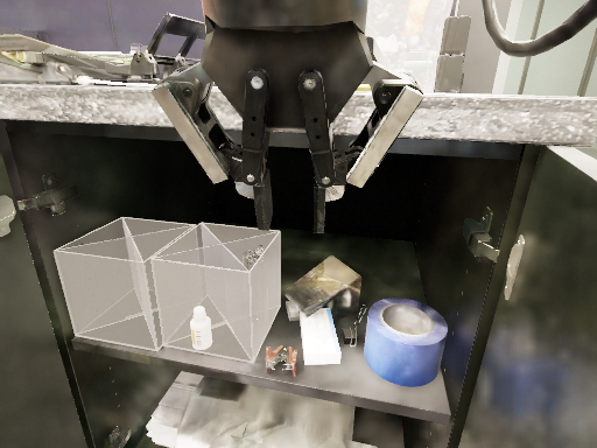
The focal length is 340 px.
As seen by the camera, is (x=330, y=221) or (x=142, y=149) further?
(x=330, y=221)

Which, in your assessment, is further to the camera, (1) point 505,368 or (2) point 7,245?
(2) point 7,245

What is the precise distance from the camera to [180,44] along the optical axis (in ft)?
2.999

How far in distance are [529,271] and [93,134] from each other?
0.459 m

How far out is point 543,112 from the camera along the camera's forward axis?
267 millimetres

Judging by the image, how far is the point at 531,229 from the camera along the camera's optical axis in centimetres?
27.9

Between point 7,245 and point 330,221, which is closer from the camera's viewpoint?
point 7,245

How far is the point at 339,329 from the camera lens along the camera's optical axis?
589mm

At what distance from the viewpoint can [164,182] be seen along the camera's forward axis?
2.501 feet

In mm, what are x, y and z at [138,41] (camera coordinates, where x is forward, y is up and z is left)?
(935, 497, 437)

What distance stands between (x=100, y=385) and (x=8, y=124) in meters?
0.469

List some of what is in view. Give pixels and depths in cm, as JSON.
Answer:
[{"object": "blue tape roll", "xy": [397, 341], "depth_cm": 45.5}, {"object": "clear plastic box", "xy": [90, 277], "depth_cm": 50.5}, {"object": "small box", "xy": [329, 281], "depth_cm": 62.3}]

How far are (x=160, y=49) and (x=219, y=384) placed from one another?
0.882m

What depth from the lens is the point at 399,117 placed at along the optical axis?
16.9cm

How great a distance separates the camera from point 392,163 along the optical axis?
883mm

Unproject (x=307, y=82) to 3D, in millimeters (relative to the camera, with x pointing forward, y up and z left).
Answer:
(162, 67, -4)

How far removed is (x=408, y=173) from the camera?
0.882m

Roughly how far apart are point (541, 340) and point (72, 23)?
1249 millimetres
